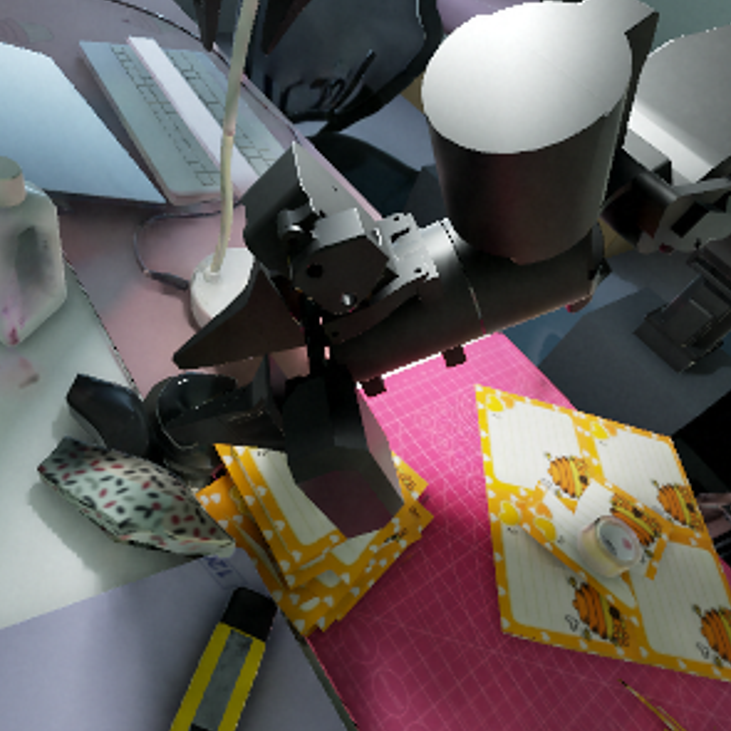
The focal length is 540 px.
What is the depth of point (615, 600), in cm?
34.9
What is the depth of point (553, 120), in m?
0.146
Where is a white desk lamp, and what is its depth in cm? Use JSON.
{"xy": [221, 281], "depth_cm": 40.3}
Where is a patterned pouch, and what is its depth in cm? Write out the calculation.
Location: (152, 491)
Endpoints: (37, 470), (227, 533)
Apparent span = sqrt((227 - 37)^2 + (533 - 470)^2) = 200 px
Real span ≈ 10.8 cm
Distance from the camera = focal length * real span / apparent span = 540 * 10.8 / 200 = 29.2 cm
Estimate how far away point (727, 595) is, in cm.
37.8
